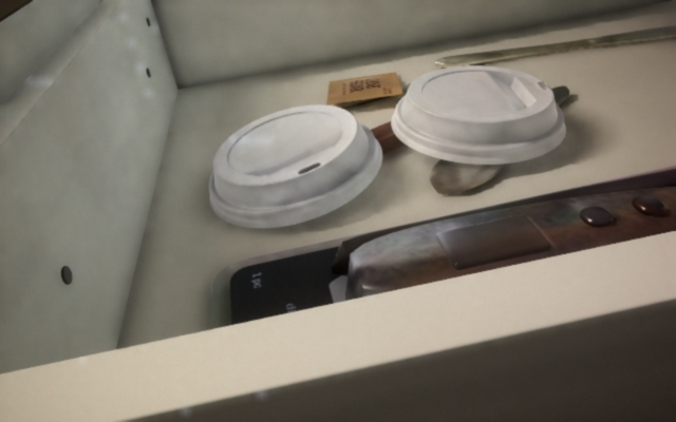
- How far does the camera sit from the metal knife at (623, 38) (metres)? Number only.
= 0.392
- How far does the camera sit from the brown sugar packet at (342, 88) (metres)? Number only.
= 0.379
- Does the surface at (595, 295) lie beyond 0.2 metres of the camera? Answer yes or no.
= No.
- What distance is the surface at (311, 237) from the camera at (metres)? Number only.
= 0.243
- What distance separates the metal knife at (623, 38) from the brown sugar packet at (342, 88) (metres)? Number only.
= 0.208
- does the surface at (245, 378) sit further than 0.1 metres away from the lens
Answer yes or no.
= No.
- What's the as-the-crow-flies distance from the surface at (655, 217) to the surface at (16, 94) (metres)? Number only.
= 0.226
- distance from the surface at (595, 211) to the surface at (567, 69) (metres)? Number only.
= 0.211
